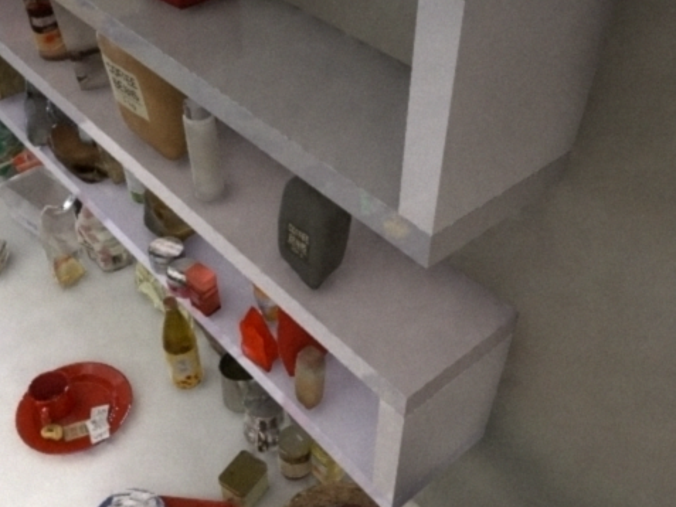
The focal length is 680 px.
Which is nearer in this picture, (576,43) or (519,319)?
(576,43)

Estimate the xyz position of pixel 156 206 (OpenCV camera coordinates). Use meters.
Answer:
(-0.320, -0.082, 1.213)

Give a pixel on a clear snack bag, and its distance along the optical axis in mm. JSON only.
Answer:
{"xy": [68, 274], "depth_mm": 1855}

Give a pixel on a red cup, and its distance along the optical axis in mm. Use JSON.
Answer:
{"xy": [46, 385], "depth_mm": 1579}

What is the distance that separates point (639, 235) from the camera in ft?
2.156

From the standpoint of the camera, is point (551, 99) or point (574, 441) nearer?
point (551, 99)

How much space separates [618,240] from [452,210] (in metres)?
0.211

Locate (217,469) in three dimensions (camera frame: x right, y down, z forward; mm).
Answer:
(-263, 474, 1470)

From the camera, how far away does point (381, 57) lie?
2.673 feet

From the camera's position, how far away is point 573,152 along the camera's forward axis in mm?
676

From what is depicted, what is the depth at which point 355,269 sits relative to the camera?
89.2cm

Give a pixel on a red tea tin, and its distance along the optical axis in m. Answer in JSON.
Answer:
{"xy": [201, 275], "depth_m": 1.106}

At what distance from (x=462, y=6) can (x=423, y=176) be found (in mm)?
143

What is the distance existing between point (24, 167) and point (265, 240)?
1.501 meters

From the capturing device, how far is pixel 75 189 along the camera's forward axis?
4.667 ft

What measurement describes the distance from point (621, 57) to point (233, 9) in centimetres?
51.4

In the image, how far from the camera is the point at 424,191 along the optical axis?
557 mm

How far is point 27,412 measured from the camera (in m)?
1.555

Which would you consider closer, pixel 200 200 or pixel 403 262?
pixel 403 262

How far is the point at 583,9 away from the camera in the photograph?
0.548 m
